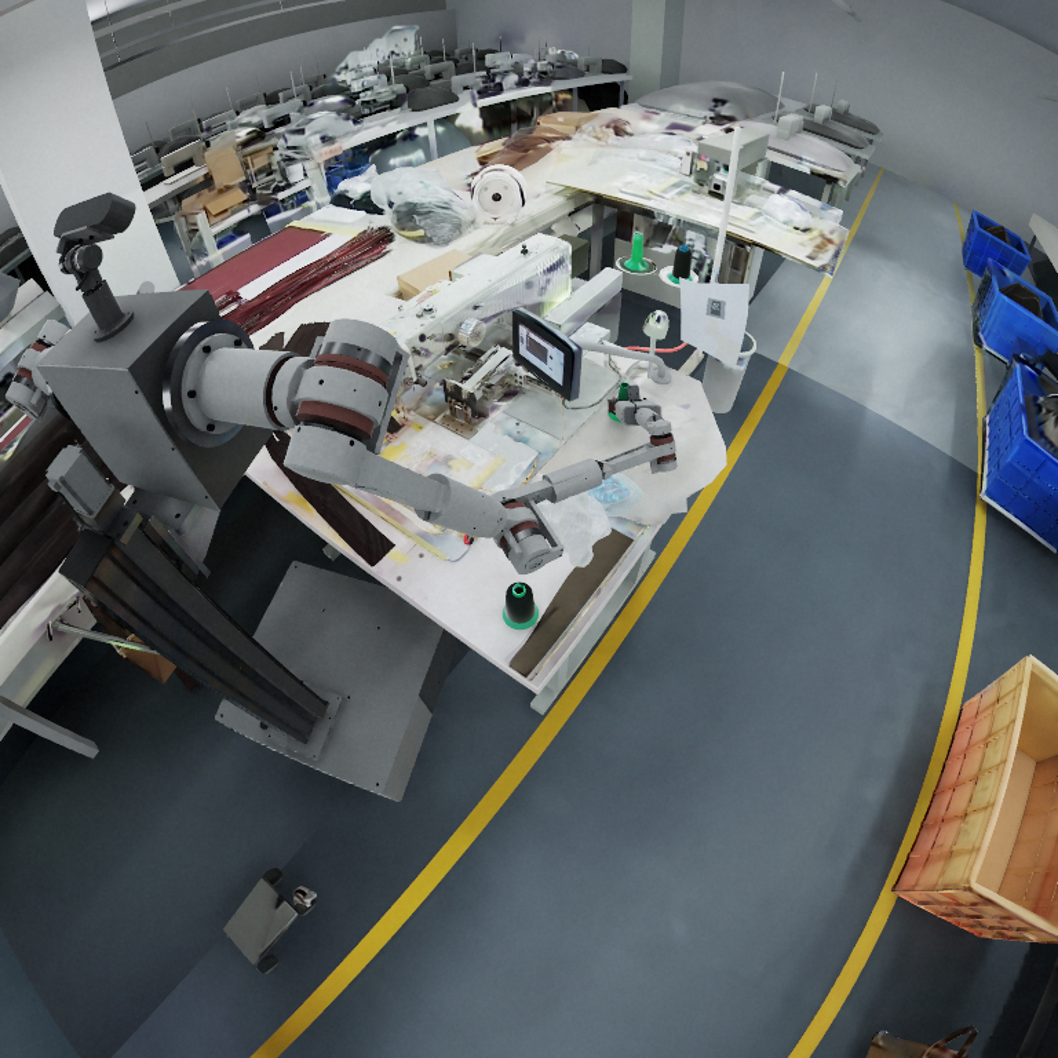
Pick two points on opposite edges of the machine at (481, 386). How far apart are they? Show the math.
Actual span ~ 12.9 cm
Edges: (469, 367), (497, 410)
Span in pixels = sqrt((497 - 469)**2 + (410 - 367)**2) = 51 px
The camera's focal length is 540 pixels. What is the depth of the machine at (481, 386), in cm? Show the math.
Depth = focal length * actual span / span in pixels = 540 * 12.9 / 51 = 136.6 cm
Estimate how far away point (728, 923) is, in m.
1.256
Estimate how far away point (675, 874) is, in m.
1.367
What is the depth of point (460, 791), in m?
1.544
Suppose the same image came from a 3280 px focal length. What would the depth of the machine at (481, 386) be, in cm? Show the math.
Depth = focal length * actual span / span in pixels = 3280 * 12.9 / 51 = 829.6 cm
